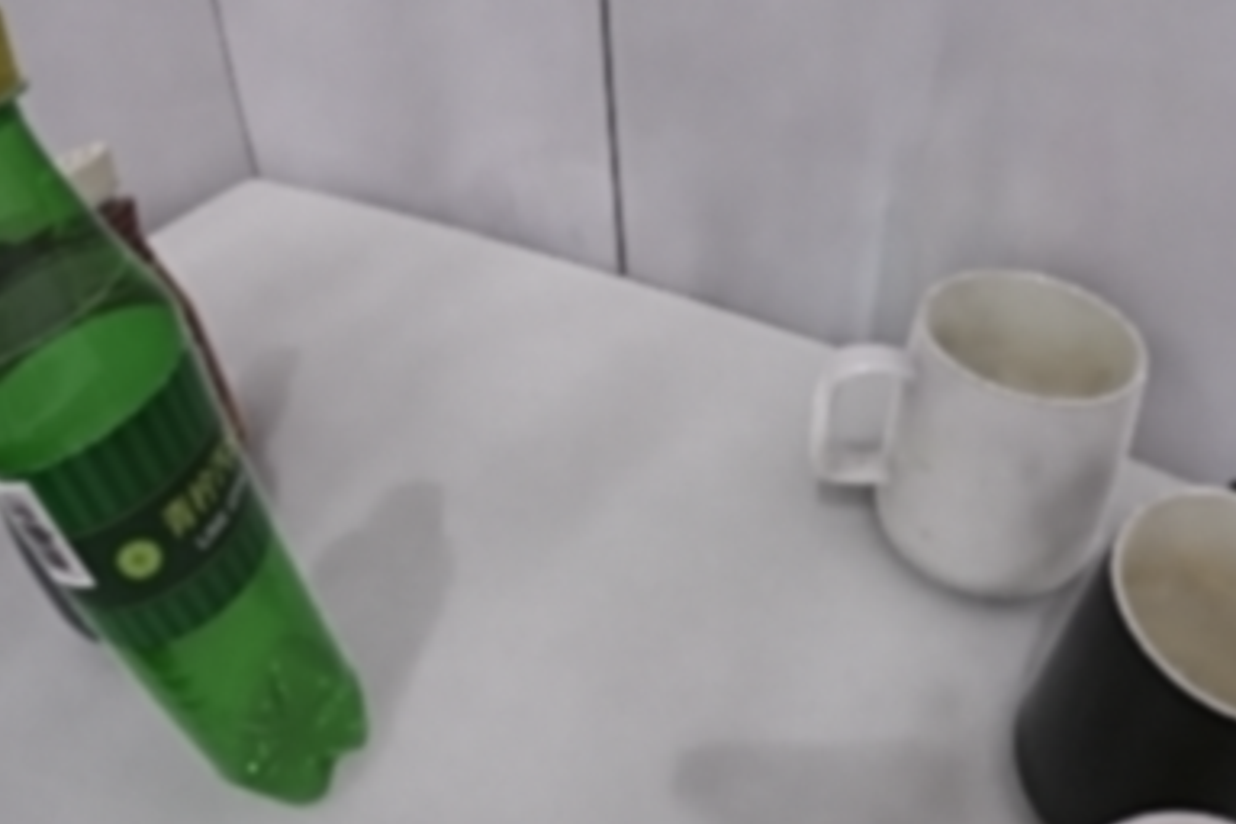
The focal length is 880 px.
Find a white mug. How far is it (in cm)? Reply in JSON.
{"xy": [1031, 477], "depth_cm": 27.4}
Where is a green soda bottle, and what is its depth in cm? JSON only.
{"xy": [188, 619], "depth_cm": 18.2}
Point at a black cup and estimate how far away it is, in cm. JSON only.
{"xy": [1147, 712], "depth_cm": 19.5}
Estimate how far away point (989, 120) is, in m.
0.313
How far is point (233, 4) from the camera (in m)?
0.504
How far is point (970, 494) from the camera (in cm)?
28.6
